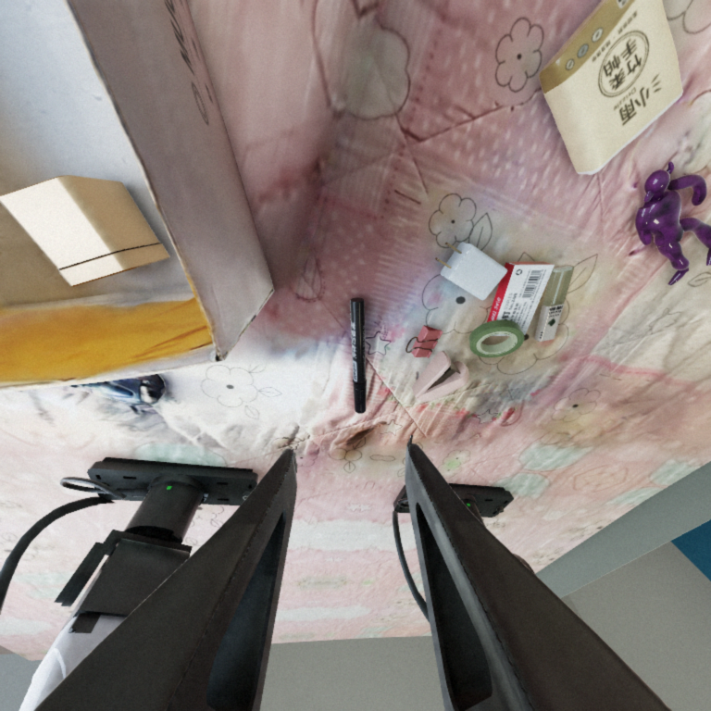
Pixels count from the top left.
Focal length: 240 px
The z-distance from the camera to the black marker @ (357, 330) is 23.1 cm.
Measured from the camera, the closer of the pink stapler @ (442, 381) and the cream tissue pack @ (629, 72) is the cream tissue pack.
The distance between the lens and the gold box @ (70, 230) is 14.4 cm.
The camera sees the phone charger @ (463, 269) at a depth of 20.2 cm.
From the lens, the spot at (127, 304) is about 17.9 cm away.
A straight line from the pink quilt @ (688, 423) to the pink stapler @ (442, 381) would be 42.4 cm long.
